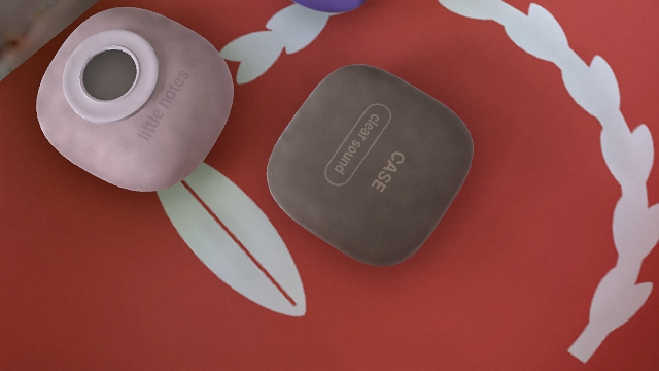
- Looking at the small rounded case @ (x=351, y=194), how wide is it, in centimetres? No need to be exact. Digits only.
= 5
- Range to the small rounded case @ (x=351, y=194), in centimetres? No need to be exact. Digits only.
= 21
